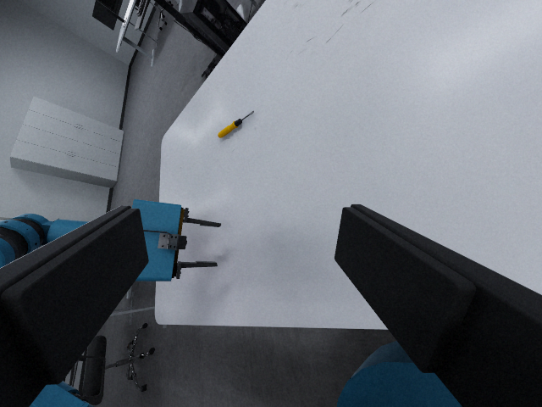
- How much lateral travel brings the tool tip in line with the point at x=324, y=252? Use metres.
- Right 0.131 metres
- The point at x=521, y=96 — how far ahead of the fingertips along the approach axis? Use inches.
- Approx. 5.9 inches
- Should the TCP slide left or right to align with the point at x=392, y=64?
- Right
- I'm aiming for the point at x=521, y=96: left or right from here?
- Right
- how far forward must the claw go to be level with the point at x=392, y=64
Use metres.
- Approx. 0.269 metres
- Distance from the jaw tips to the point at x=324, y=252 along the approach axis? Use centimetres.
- Approx. 20.0 centimetres
